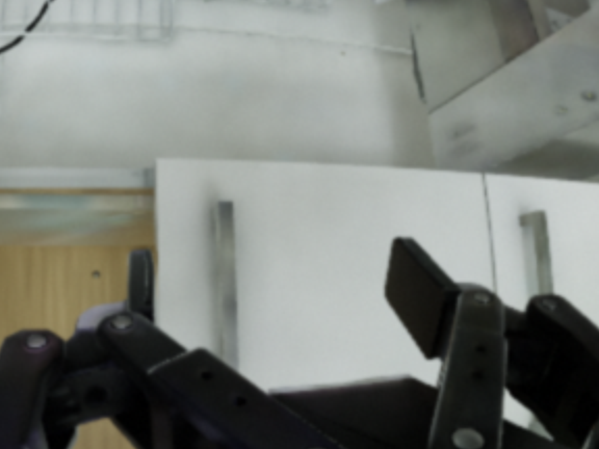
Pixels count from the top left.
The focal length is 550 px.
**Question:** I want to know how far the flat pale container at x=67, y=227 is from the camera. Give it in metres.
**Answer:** 0.531 metres.

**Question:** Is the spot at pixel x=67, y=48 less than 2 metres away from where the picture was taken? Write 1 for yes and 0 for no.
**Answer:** 1

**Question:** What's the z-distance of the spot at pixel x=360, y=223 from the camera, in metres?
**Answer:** 0.501 metres.

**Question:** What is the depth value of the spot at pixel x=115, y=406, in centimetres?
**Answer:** 11.2 centimetres.

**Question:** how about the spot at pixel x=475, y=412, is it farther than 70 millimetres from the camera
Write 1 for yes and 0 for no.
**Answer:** 1

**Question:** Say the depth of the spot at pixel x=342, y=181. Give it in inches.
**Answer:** 19.8 inches.

